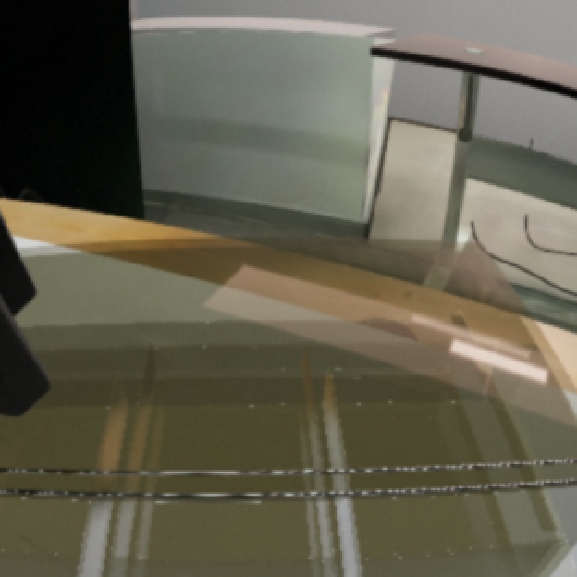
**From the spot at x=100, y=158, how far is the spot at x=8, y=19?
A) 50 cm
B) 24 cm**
A)

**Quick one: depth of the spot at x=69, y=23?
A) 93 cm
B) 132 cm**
B)

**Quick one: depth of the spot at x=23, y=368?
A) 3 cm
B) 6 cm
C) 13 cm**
C)

